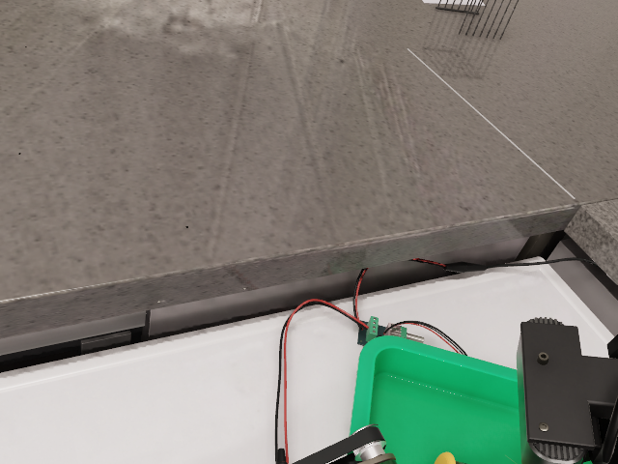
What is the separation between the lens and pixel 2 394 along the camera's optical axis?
1.460ft

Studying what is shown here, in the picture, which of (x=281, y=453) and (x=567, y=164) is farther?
(x=567, y=164)

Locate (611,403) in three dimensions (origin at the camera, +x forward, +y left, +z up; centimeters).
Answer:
(27.9, -13.9, -7.8)

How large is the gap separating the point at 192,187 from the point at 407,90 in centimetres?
33.8

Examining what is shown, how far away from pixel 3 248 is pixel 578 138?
64.5cm

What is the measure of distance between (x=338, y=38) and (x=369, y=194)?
0.32 meters

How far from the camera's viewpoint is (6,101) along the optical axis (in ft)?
1.78

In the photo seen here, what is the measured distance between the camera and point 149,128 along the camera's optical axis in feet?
1.85

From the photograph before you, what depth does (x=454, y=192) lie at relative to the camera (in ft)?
1.97

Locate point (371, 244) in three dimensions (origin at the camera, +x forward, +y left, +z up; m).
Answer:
(0.524, -0.054, -0.010)

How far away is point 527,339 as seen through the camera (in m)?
0.31

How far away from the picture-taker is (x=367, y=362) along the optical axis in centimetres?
49.7

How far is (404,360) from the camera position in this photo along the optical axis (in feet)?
1.71

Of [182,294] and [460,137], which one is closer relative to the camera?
[182,294]

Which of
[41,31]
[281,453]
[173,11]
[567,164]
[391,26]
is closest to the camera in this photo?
[281,453]

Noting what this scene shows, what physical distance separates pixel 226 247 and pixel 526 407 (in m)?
0.26

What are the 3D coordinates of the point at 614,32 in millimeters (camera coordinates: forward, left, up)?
(1086, -545, 355)

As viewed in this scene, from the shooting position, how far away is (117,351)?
1.609 feet

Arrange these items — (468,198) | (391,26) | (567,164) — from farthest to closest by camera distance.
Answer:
(391,26) → (567,164) → (468,198)

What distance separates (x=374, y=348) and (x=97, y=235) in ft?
0.79

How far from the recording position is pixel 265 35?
75.8cm

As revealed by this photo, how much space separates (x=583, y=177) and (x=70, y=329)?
0.55 metres

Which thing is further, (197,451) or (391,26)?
(391,26)
